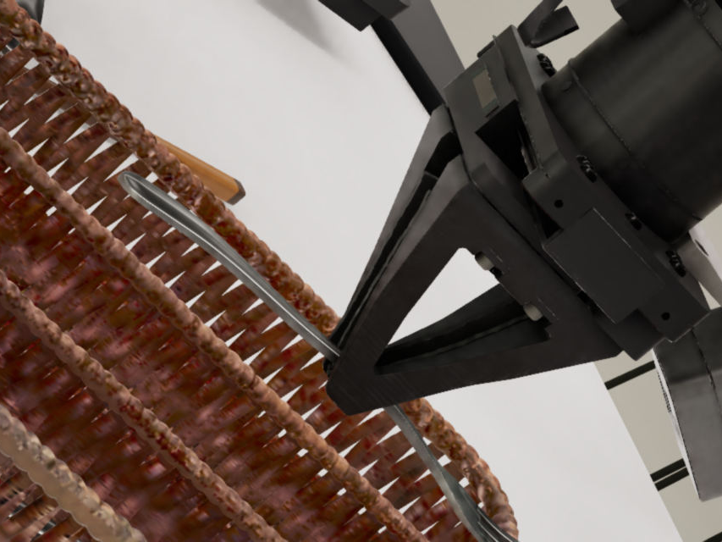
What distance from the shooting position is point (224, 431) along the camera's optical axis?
1057mm

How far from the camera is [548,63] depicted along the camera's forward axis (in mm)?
995

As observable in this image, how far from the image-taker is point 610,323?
945 mm

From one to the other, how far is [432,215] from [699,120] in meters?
0.077

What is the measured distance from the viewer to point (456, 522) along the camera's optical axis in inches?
45.71

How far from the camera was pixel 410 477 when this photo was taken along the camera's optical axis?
3.809 feet

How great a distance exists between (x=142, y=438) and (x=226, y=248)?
0.187 ft

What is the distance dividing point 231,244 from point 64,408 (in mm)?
165

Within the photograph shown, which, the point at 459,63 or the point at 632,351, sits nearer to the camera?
the point at 632,351

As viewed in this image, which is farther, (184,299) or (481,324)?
(184,299)

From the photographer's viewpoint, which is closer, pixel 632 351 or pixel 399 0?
pixel 632 351

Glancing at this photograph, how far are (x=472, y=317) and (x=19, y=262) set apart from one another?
13.6 centimetres

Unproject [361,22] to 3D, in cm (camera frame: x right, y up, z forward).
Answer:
(0.0, 10.6, 150.4)

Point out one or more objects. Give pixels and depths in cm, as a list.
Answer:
- silver fork [211, 239]: 96.6 cm

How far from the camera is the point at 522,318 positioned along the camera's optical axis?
98.2cm

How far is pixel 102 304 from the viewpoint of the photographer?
1035mm

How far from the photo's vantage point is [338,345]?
3.221 ft

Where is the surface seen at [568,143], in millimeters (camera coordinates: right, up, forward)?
(55, 34, 939)
